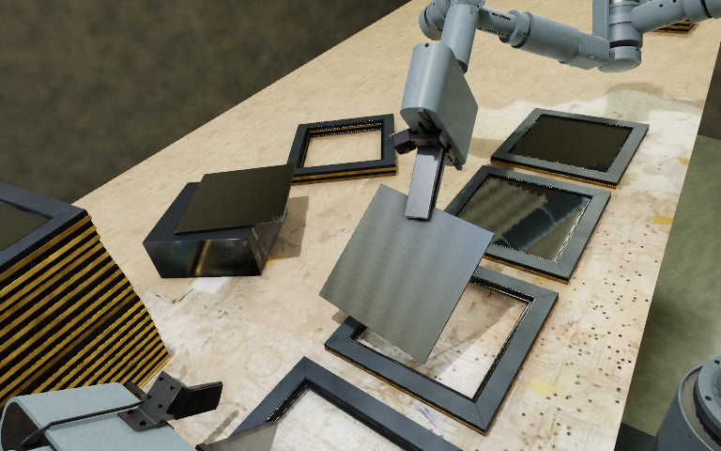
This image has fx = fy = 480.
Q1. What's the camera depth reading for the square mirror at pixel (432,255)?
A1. The square mirror at pixel (432,255) sits about 0.547 m away.

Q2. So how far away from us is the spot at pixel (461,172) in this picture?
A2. Approximately 0.857 m.

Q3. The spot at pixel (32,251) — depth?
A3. Estimated at 0.436 m.

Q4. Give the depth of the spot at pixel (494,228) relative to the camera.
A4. Estimated at 0.709 m.

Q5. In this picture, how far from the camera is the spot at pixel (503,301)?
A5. 0.611 m.

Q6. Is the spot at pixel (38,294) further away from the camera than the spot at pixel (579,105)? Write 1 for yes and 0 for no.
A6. 0

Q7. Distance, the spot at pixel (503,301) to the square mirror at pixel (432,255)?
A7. approx 0.134 m

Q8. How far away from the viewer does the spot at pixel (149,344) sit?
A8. The spot at pixel (149,344) sits about 0.582 m away.

